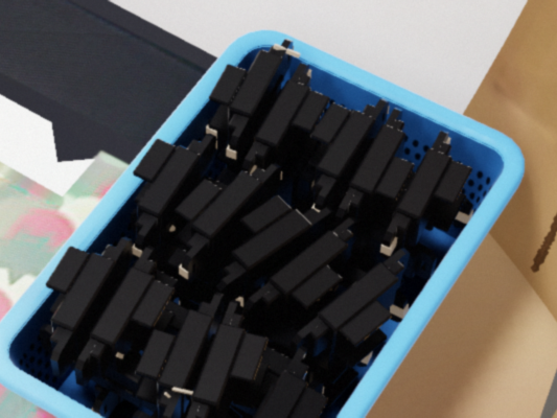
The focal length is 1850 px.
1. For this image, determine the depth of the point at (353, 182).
961 millimeters
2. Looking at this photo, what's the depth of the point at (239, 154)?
994 millimeters
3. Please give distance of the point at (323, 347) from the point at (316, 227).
66 millimeters
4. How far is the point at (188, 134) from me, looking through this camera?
1015 millimeters
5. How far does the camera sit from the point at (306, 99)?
991 millimeters
